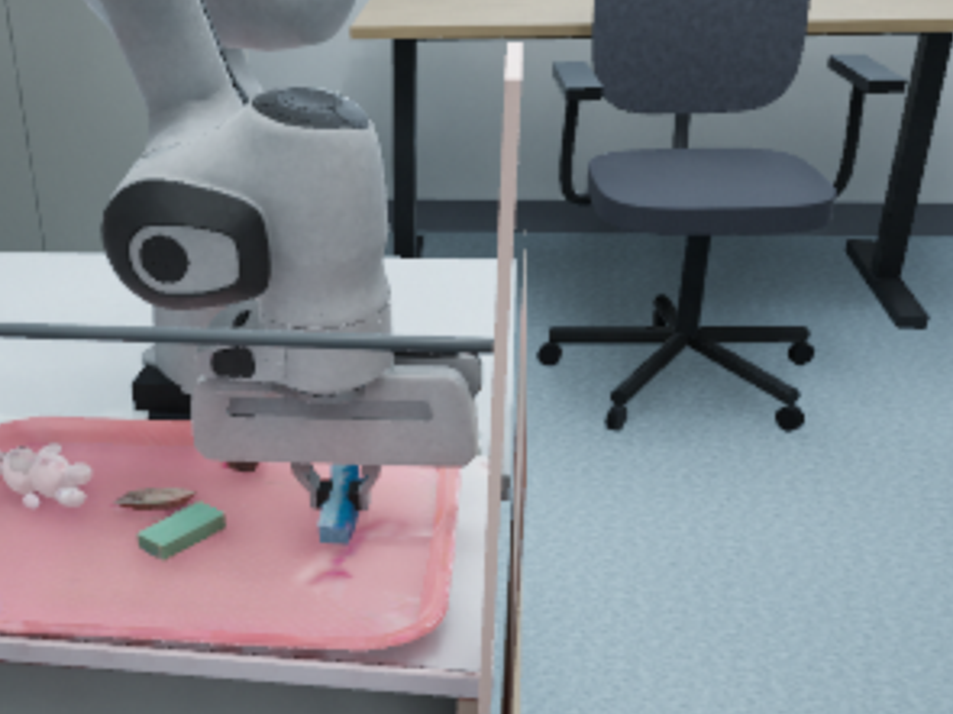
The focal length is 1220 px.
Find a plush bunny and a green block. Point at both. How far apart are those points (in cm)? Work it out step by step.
Plush bunny: at (20, 463), depth ≈ 95.5 cm
Green block: at (198, 528), depth ≈ 89.7 cm
Gap in the image plane ≈ 15.3 cm
Depth gap = 95.5 - 89.7 = 5.8 cm
Total distance = sqrt(gap in the image plane^2 + depth gap^2) = sqrt(15.3^2 + 5.8^2) = 16.4 cm
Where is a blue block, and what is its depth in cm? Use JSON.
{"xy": [337, 508], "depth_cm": 88.3}
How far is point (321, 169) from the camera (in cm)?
71.1
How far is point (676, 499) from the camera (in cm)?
238.6
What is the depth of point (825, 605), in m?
2.066
